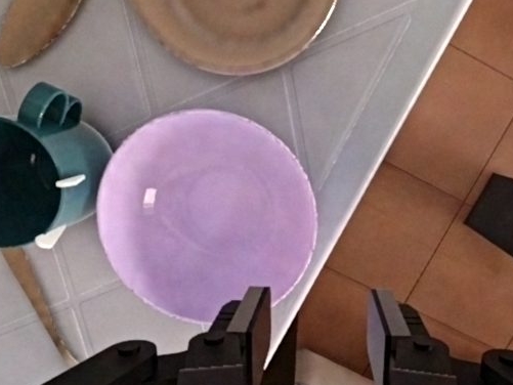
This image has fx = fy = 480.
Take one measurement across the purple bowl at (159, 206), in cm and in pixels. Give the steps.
Physical size ≈ 15.2 cm
Opposite edges: (101, 242), (310, 185)
Size in pixels = √((310 − 101)² + (242 − 185)²) = 217 px
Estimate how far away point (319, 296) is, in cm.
121.9
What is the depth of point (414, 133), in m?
1.129
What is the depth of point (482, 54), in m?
1.089
